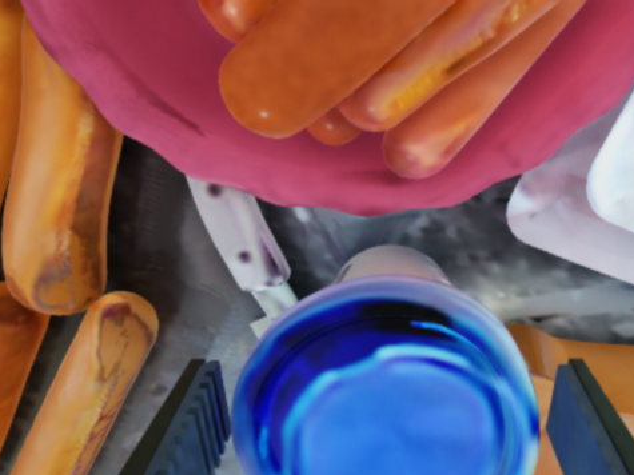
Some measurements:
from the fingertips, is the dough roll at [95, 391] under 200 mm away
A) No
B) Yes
B

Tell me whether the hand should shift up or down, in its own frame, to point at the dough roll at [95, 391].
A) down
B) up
A

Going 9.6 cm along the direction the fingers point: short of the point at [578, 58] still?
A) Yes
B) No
B

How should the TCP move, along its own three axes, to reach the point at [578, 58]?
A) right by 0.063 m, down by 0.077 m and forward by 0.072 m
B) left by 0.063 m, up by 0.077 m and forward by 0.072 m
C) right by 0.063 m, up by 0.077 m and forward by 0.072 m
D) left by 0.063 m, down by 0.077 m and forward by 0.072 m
C

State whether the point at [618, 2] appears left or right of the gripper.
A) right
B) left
A

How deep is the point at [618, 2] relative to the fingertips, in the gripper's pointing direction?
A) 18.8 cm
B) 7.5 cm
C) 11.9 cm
B

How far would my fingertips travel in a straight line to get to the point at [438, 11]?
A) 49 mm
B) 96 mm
B

